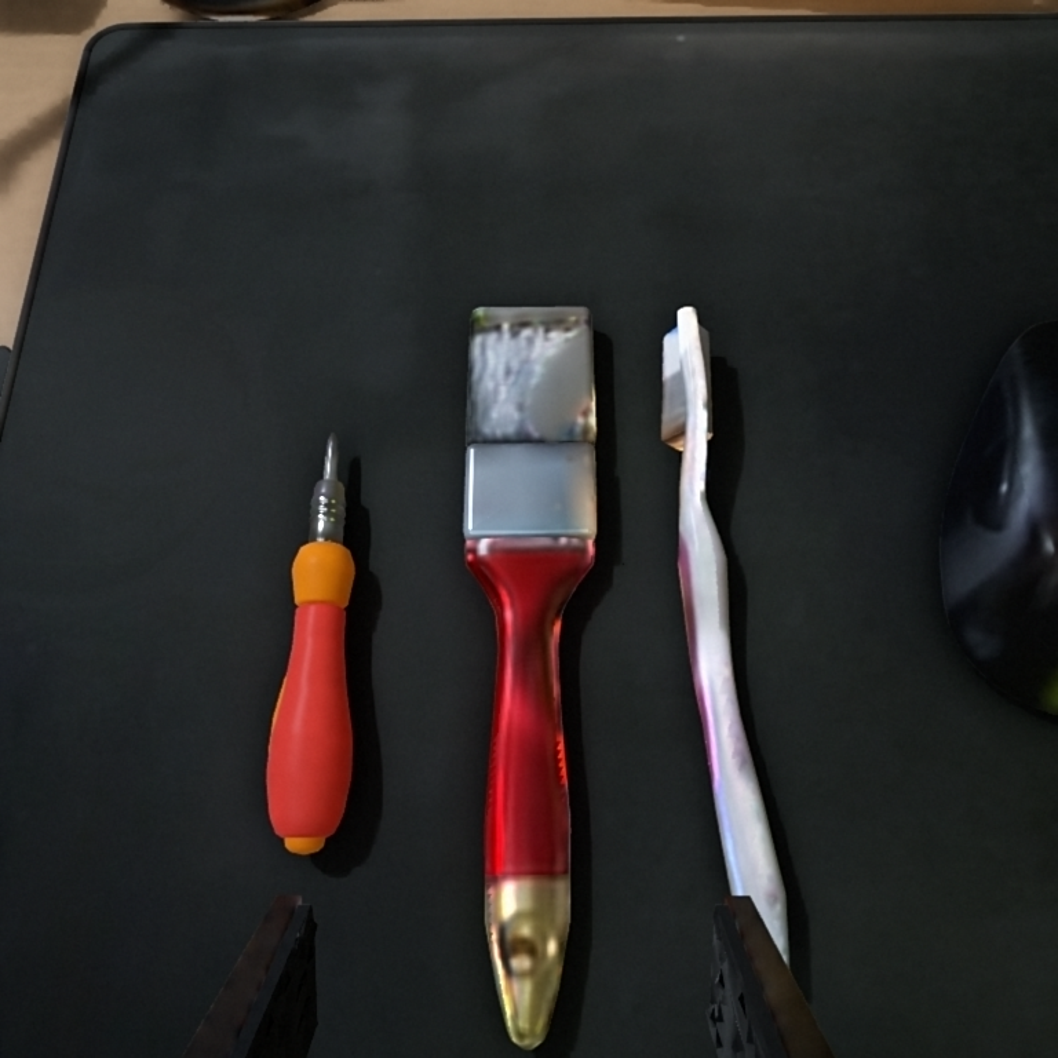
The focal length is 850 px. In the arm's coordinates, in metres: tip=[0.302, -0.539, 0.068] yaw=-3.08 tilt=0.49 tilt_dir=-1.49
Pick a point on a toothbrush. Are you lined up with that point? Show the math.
Toothbrush: at (711, 626)
Where the gripper would land: (521, 917)
Offset right in the image ≈ 0.050 m
Offset up in the image ≈ 0.070 m
Image right, in the arm's axes = (cos(yaw), sin(yaw)) = (cos(-3.08), sin(-3.08)) = (-0.998, -0.062)
Image up, in the arm's axes = (-sin(yaw), cos(yaw)) = (0.062, -0.998)
Move = offset right × image right + offset up × image up = 0.050 × (-0.998, -0.062) + 0.070 × (0.062, -0.998) = (-0.046, -0.073) m
New position = tip + move = (0.302, -0.539) + (-0.046, -0.073) = (0.256, -0.612) m
Length of the move = √((-0.046)² + (-0.073)²) = 0.086 m
Lined up (within 0.02 m)? 0.086 ≥ 0.02, so no
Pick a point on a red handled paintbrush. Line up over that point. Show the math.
Red handled paintbrush: at (539, 398)
Where the gripper would land: (521, 917)
Offset right in the image ≈ 0.005 m
Offset up in the image ≈ 0.138 m
Image right, in the arm's axes = (cos(yaw), sin(yaw)) = (cos(-3.08), sin(-3.08)) = (-0.998, -0.062)
Image up, in the arm's axes = (-sin(yaw), cos(yaw)) = (0.062, -0.998)
Move = offset right × image right + offset up × image up = 0.005 × (-0.998, -0.062) + 0.138 × (0.062, -0.998) = (0.004, -0.138) m
New position = tip + move = (0.302, -0.539) + (0.004, -0.138) = (0.306, -0.677) m
Length of the move = √(0.004² + (-0.138)²) = 0.138 m
Lined up already (within 0.02 m)? 0.138 ≥ 0.02, so no
